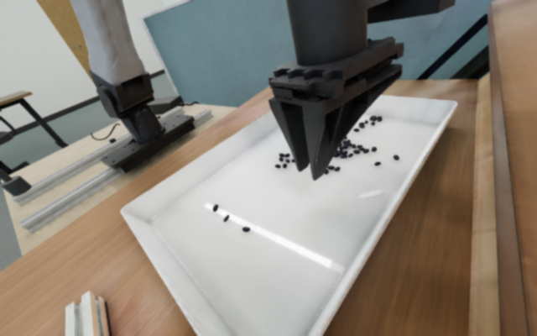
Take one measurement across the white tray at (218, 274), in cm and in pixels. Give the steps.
Real span ≈ 34.4 cm
Edges: (176, 301), (448, 123)
Apparent span = √((448 - 176)² + (301 - 123)²) = 325 px
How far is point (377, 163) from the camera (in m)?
0.270
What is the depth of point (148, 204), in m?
0.284
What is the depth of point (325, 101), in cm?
15.2
